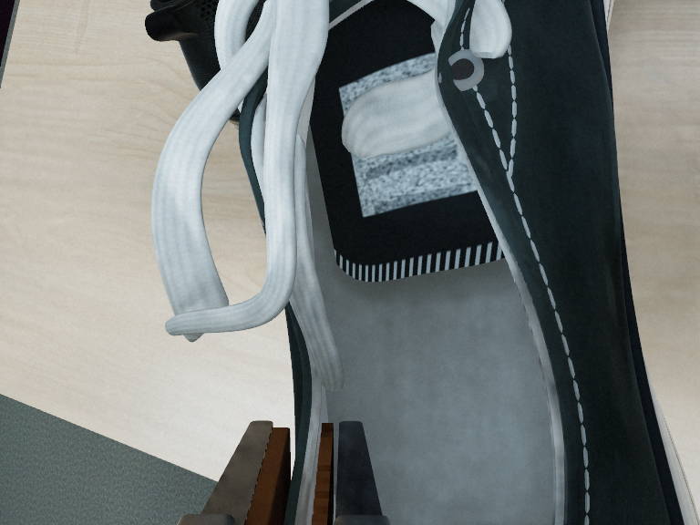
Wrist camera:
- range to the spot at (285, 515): 4.2 inches.
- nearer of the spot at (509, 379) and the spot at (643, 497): The spot at (643, 497).
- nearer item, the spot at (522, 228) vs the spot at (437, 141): The spot at (522, 228).
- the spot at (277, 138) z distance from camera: 3.3 inches.
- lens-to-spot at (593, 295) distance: 3.9 inches.
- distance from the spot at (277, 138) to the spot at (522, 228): 1.3 inches.
